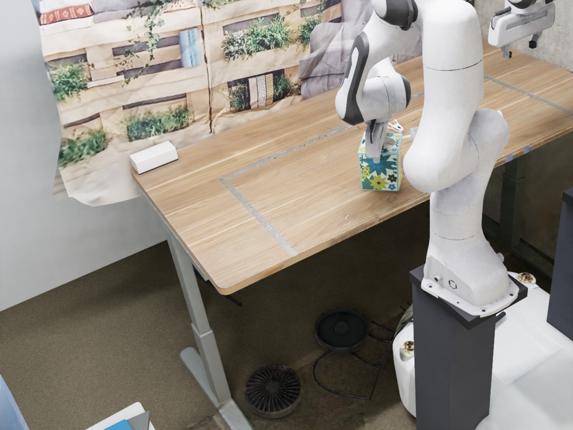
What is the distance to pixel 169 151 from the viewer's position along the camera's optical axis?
84.97 inches

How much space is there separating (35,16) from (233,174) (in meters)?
1.120

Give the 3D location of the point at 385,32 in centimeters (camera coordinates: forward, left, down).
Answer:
(140.7, -20.7, -38.1)

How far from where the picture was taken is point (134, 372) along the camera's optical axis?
262.0 cm

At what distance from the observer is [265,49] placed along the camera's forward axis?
2217 millimetres

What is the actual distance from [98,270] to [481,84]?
233.8 cm

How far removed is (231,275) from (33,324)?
159.9 centimetres

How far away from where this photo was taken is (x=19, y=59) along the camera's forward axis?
2.592m

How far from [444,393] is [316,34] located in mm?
1250

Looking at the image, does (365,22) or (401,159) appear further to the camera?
(365,22)

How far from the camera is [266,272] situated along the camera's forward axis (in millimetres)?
1696

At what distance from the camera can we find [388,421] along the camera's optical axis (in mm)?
2288

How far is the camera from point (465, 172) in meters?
1.327

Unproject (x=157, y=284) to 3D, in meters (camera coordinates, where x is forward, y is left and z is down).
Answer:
(3.027, 0.580, 0.314)

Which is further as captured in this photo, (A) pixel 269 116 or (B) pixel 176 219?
(A) pixel 269 116

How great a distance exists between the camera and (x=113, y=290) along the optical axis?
303.5 cm

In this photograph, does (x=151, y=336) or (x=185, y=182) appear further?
(x=151, y=336)
